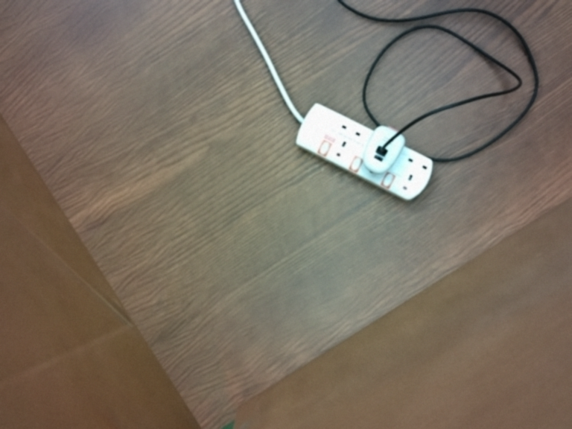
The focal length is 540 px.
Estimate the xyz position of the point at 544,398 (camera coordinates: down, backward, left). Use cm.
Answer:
(12.7, -37.2, -18.0)

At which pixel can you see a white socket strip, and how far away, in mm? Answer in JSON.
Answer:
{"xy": [343, 136], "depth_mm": 789}

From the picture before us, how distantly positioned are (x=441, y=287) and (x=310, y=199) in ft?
0.757

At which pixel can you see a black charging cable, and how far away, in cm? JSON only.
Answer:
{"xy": [498, 62], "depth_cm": 76.8}

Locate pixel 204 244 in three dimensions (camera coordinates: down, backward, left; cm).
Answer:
(4.7, -83.7, 12.7)

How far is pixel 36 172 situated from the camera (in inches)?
34.00

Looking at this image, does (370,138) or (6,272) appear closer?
(6,272)

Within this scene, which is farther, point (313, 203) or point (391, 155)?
point (313, 203)

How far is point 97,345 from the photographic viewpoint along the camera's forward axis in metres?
0.715

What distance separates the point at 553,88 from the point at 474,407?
550mm

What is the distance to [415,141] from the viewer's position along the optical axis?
80.3 cm

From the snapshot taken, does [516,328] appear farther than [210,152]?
No

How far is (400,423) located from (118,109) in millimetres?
636

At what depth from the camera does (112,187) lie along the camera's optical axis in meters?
0.854

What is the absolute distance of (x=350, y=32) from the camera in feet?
2.677

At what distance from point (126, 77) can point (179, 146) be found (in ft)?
0.467

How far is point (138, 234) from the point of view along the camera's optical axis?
0.849 m

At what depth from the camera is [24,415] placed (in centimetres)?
52.4

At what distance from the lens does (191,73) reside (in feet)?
2.764
